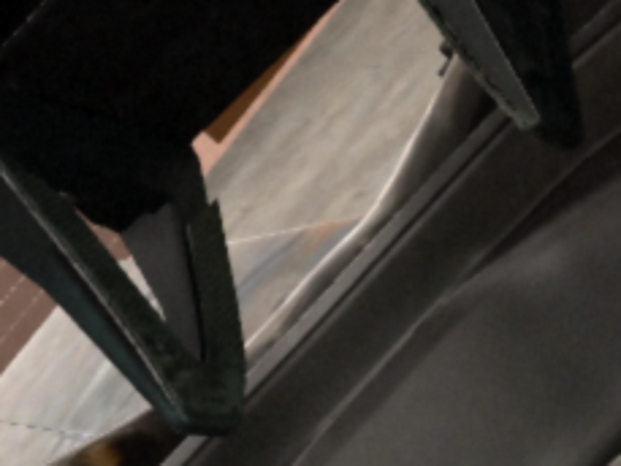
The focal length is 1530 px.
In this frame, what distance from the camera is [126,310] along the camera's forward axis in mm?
267

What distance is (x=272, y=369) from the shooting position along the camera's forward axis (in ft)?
1.030

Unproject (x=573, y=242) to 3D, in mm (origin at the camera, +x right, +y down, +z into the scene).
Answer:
(54, 2, 310)

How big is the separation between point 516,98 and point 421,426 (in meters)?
0.108

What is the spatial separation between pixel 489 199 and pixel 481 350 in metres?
0.032

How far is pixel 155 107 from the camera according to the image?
31.7 centimetres

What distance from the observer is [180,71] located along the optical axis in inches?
12.22

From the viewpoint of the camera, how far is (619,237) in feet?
1.006

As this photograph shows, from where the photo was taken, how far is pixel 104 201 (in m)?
0.302

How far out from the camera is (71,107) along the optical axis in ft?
1.034

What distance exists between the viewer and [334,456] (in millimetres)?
316

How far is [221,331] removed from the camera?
28.1cm

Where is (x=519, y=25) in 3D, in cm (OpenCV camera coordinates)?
(3.4, -3.4, 24.9)

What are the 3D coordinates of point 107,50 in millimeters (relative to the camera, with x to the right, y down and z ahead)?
(-39, -36, 305)
